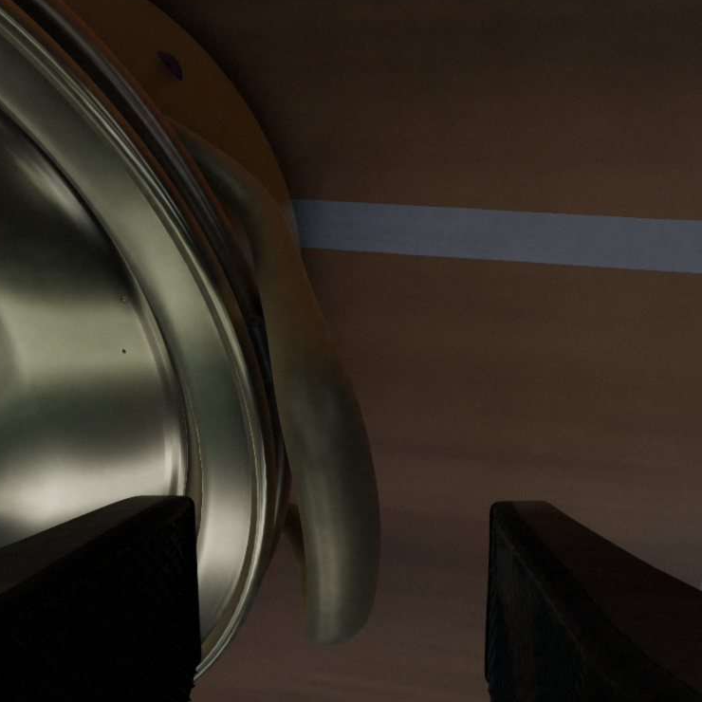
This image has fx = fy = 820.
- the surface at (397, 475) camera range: 0.216m
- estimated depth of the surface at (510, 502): 0.088m
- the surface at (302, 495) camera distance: 0.099m
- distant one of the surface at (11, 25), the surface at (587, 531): the surface at (11, 25)
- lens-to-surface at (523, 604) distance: 0.072m
